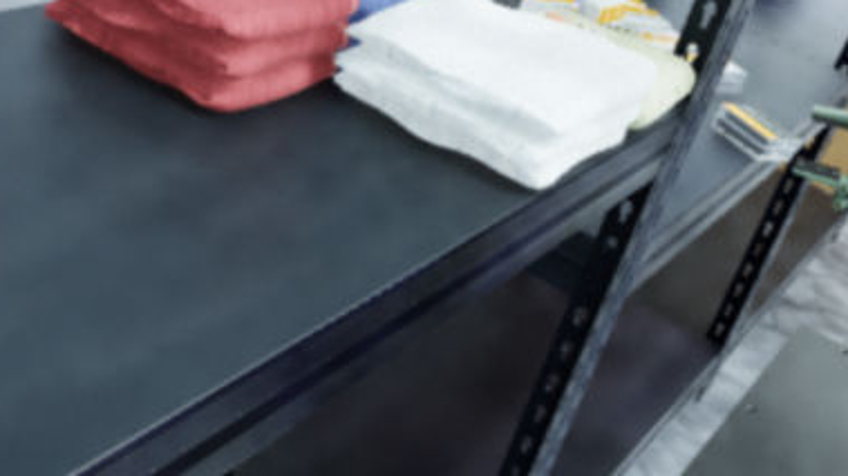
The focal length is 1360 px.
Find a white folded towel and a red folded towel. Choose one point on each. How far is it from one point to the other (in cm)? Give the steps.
White folded towel: pixel (502, 45), depth ≈ 93.1 cm
Red folded towel: pixel (280, 23), depth ≈ 84.6 cm
Offset across the image ≈ 14.6 cm
Depth offset = 93.1 - 84.6 = 8.5 cm
Straight-line distance = sqrt(offset across the image^2 + depth offset^2) = sqrt(14.6^2 + 8.5^2) = 16.9 cm
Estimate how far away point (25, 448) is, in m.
0.532
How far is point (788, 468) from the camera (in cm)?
136.5
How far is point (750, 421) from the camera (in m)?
1.424
